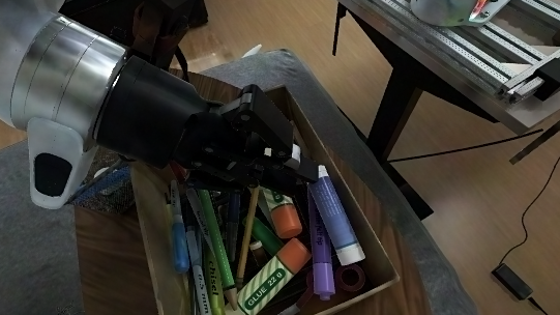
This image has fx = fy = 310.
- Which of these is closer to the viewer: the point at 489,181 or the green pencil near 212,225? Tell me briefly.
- The green pencil near 212,225, it seems.
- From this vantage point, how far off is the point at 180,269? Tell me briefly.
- Roughly 30.4 cm from the viewpoint.
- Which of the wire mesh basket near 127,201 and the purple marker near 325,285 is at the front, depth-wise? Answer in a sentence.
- The purple marker is the nearer one.
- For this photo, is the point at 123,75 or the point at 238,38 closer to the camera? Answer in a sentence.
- The point at 123,75 sits closer.
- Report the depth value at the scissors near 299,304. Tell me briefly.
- Maybe 30.4 cm.
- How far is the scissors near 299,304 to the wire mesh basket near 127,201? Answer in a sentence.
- My estimate is 26.4 cm.
